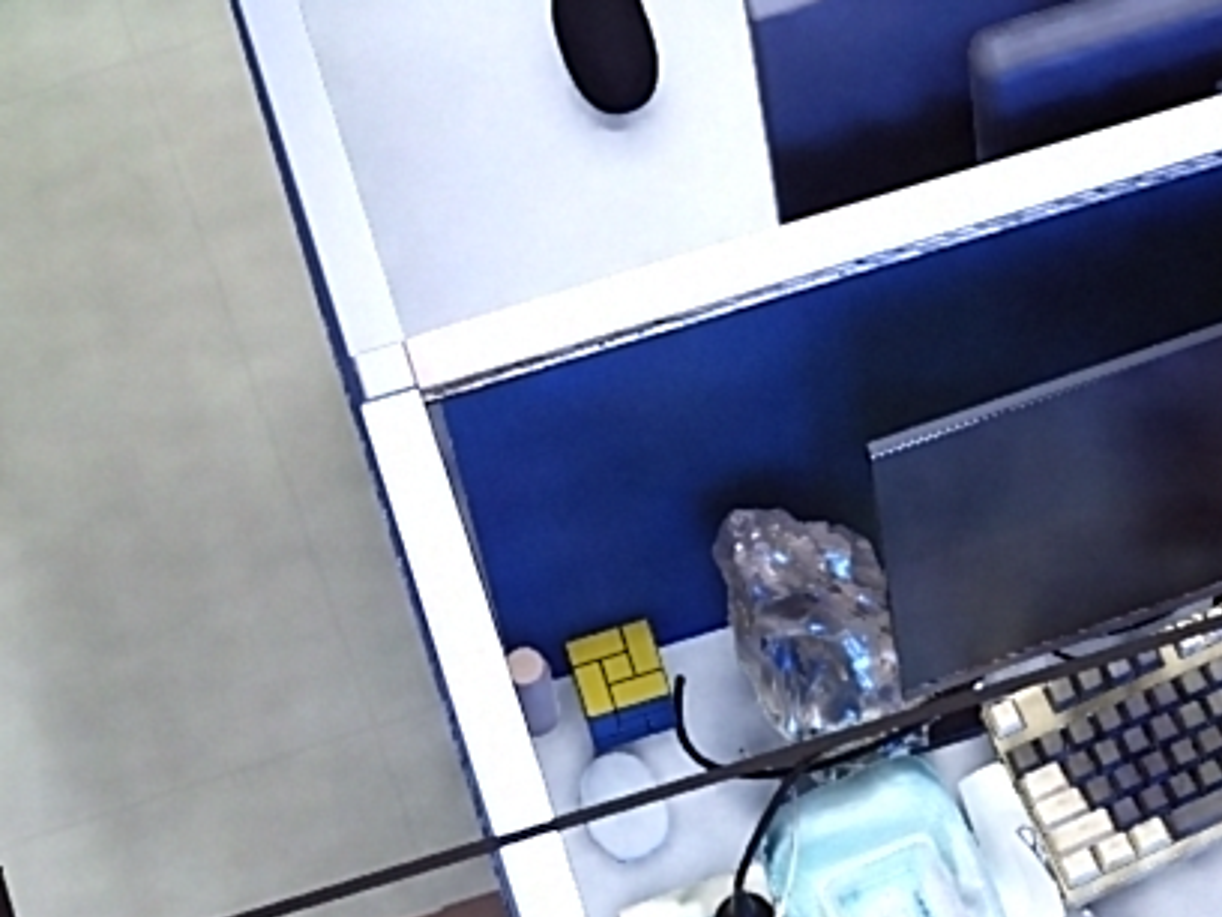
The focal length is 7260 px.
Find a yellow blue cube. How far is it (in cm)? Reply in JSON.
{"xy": [627, 705], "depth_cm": 448.7}
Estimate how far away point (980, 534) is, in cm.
418.0
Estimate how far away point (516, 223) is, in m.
4.670
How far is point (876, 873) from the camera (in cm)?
444.5
